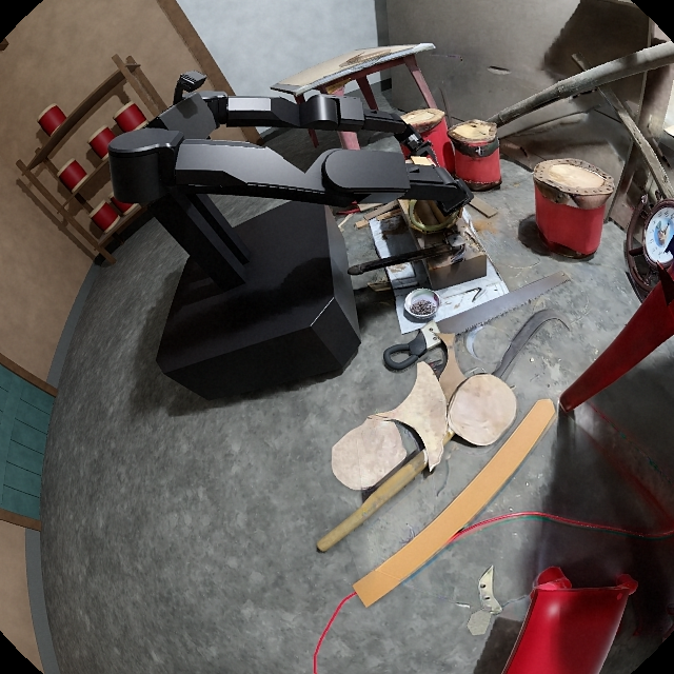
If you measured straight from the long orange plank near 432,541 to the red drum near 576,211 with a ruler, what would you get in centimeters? 91.4 cm.
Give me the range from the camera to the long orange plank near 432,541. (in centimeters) 54.7 cm.
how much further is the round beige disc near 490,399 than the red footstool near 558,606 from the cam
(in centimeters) 38.0 cm.
